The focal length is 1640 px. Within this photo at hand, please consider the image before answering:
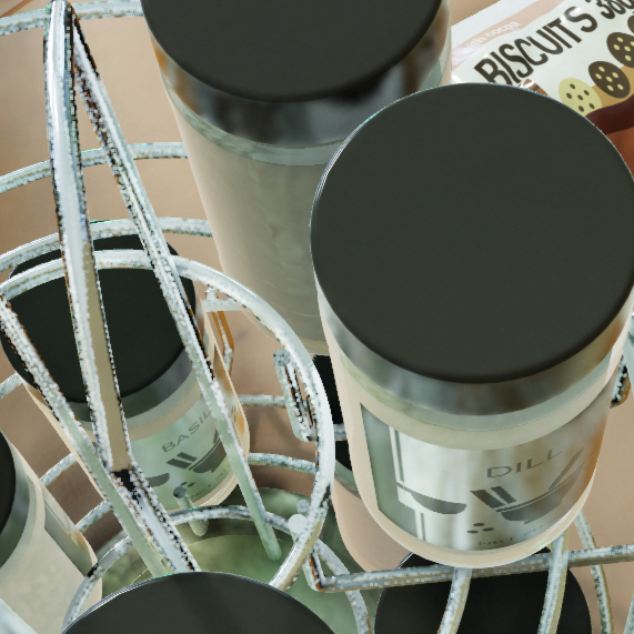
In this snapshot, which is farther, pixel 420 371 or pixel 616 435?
pixel 616 435

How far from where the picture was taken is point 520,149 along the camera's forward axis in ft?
0.694

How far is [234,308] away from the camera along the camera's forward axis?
1.354 ft

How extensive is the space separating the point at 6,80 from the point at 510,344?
328 millimetres

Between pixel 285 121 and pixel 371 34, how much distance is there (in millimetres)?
16

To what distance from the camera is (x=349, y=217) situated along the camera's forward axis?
210 mm

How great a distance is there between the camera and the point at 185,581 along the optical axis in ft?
0.631

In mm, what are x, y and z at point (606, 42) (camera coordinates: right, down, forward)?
(80, -76, 455)

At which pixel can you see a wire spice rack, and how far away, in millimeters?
(161,544), 204 millimeters

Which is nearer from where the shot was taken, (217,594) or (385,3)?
(217,594)

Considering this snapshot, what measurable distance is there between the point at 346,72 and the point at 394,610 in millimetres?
134

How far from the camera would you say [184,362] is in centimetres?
34.9

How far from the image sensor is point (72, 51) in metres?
0.196

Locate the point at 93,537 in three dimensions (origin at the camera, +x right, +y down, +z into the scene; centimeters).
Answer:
(-6.0, 5.9, 43.8)

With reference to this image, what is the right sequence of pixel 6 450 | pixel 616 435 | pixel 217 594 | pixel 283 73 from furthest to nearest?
pixel 616 435 → pixel 6 450 → pixel 283 73 → pixel 217 594

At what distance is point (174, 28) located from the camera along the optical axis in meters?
0.223

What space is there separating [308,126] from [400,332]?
0.037 meters

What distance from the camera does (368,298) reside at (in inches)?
8.07
